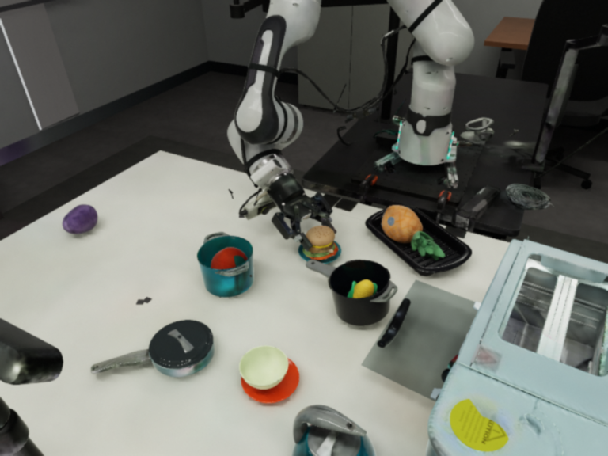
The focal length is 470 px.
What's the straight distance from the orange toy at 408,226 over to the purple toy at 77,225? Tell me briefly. Just about 78.3 centimetres.
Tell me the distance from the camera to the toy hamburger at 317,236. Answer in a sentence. I'd estimate 103.2 centimetres.
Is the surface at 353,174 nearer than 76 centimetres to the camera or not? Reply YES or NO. NO
